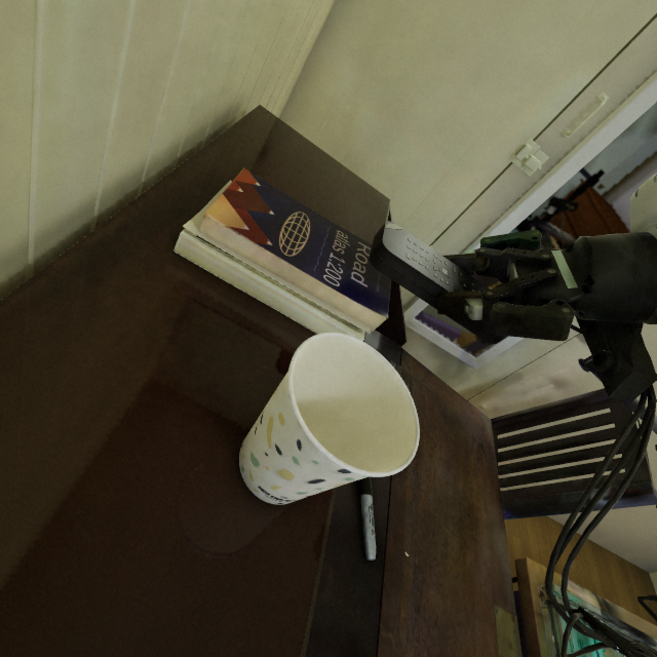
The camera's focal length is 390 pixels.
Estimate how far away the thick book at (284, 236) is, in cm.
37.2
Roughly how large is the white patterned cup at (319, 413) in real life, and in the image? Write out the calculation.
True size ≈ 10.8 cm
Opposite edges: (248, 433), (408, 390)
Size in pixels = sqrt((408 - 248)^2 + (433 - 390)^2) = 166 px
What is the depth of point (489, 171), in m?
1.039
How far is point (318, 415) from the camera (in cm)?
29.8
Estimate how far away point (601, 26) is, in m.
0.813
